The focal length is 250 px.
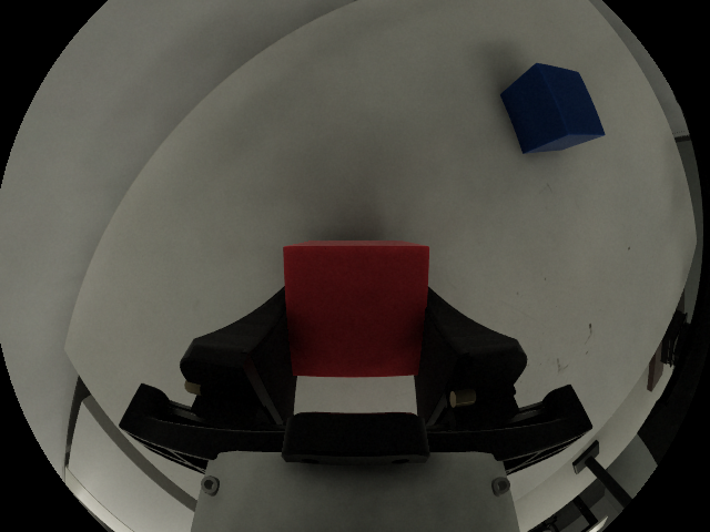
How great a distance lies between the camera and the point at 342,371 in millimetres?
89

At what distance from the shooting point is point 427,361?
3.09 inches

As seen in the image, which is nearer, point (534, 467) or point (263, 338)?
point (263, 338)

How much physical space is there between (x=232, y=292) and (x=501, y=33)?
31.2 centimetres

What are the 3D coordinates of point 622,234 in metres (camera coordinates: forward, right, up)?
(0.149, 0.277, 0.033)

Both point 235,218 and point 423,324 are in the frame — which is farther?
point 235,218

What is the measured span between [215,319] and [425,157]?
178mm

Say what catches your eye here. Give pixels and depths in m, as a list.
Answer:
- red cube (373, 318): 0.086 m
- blue cube (558, 106): 0.090 m

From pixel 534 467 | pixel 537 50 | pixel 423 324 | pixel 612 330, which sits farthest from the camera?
pixel 534 467

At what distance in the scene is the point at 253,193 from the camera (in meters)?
0.145

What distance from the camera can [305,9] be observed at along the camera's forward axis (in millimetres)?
111

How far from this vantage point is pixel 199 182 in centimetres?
14.3

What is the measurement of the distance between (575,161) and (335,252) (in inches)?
8.68

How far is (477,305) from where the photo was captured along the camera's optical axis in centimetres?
15.5

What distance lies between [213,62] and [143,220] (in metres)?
0.128

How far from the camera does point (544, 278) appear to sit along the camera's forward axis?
6.05 inches

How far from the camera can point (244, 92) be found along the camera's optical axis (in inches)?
5.31

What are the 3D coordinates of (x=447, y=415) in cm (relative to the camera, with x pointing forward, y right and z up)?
(6.0, 2.7, -4.3)
